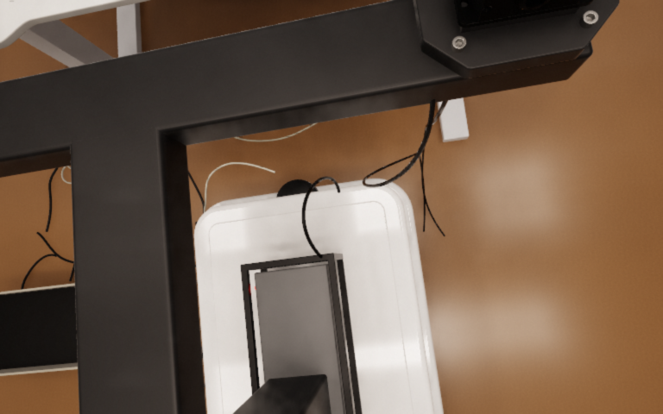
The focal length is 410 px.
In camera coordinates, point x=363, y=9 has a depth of 12.0in.
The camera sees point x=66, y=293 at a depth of 46.2in.
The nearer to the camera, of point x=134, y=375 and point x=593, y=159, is point x=134, y=375.
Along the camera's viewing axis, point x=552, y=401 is 42.3in out.
